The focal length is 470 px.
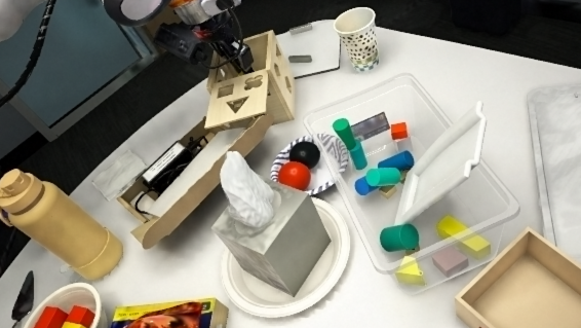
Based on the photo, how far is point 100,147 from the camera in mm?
2660

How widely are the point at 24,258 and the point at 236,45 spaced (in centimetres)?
65.4

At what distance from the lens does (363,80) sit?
101.2 centimetres

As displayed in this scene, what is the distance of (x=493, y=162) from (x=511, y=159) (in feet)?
0.093

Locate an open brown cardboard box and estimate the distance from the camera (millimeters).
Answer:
(154, 226), 769 millimeters

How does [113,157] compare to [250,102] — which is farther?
[113,157]

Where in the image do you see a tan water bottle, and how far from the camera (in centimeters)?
(63, 217), 80.2 centimeters

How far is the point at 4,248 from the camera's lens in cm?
106.2

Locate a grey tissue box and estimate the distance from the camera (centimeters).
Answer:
[291, 241], 67.9 centimeters

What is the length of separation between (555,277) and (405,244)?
0.643 feet

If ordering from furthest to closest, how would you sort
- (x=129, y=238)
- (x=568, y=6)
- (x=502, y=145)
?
(x=568, y=6) → (x=129, y=238) → (x=502, y=145)

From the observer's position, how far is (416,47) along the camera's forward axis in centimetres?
102.2

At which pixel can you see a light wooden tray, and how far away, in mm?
(527, 299), 604 mm

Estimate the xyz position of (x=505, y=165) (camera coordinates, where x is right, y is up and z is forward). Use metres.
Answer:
(0.350, -0.002, 0.751)

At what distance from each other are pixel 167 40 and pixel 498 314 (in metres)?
0.701

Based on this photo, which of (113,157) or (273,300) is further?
(113,157)

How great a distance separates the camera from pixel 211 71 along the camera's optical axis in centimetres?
98.0

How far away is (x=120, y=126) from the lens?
2.726m

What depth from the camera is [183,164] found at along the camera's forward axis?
3.195 feet

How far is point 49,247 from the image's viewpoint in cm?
82.0

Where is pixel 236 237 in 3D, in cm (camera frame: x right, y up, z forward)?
(-7.8, -10.5, 67.5)
